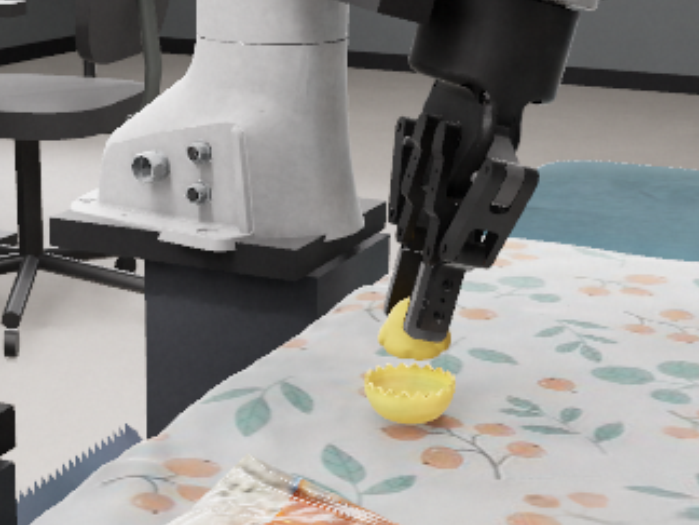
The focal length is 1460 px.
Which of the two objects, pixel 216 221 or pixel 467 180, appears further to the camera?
pixel 216 221

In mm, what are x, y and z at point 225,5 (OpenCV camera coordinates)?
(-86, -179, 1012)

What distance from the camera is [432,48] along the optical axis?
27.27 inches

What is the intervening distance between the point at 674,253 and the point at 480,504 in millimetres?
493

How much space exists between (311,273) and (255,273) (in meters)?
0.040

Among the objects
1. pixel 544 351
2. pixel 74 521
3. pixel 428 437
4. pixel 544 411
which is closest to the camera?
pixel 74 521

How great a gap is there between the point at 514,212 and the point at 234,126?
0.378m

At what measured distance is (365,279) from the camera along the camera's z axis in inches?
43.45

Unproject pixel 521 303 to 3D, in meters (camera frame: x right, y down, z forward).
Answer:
(0.112, 0.027, 0.960)

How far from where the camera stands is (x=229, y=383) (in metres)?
0.793

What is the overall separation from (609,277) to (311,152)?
22.7 cm

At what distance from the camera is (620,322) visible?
928mm

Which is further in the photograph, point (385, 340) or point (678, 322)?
point (678, 322)

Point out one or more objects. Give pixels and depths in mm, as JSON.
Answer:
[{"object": "yellow toy half eggshell", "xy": [387, 385], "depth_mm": 769}]

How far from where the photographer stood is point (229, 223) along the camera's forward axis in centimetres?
103.5

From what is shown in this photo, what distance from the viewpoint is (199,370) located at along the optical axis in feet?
3.520

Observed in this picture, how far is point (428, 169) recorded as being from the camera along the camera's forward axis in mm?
733

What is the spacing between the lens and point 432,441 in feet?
2.369
